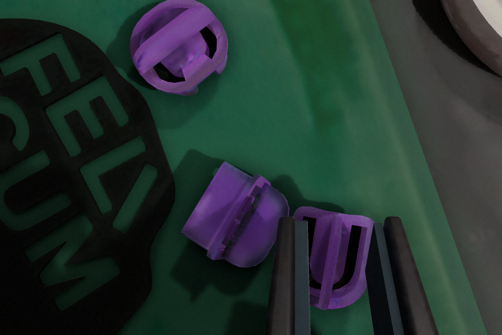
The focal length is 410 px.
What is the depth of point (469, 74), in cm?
14.1
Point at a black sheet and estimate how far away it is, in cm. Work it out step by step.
Position in the image: (117, 305)
Endpoints: (28, 176), (172, 176)
Span in pixels = 172 − 28 = 144 px
Real span ≈ 4.6 cm
Depth = focal length × real span ÷ span in pixels = 410 × 4.6 ÷ 144 = 13.1 cm
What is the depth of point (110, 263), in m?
0.133
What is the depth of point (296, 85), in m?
0.137
